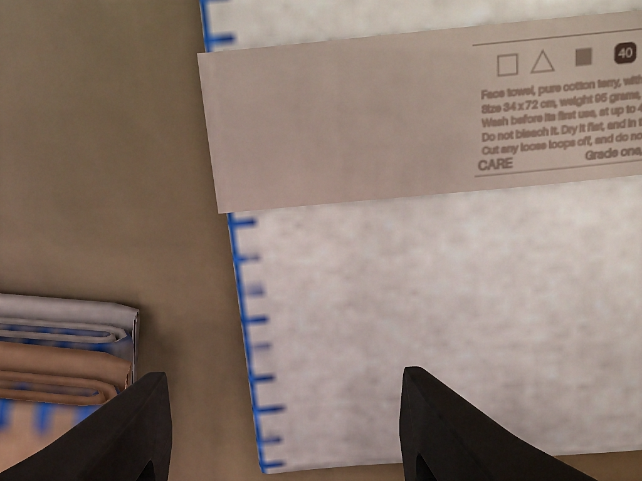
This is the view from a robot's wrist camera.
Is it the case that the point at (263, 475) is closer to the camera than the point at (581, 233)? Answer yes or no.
No.
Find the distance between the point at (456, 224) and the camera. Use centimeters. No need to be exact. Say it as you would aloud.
Eighteen centimetres.
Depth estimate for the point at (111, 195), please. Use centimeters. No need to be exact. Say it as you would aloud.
Twenty centimetres.
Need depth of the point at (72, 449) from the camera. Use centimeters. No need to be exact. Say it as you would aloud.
Eight centimetres.
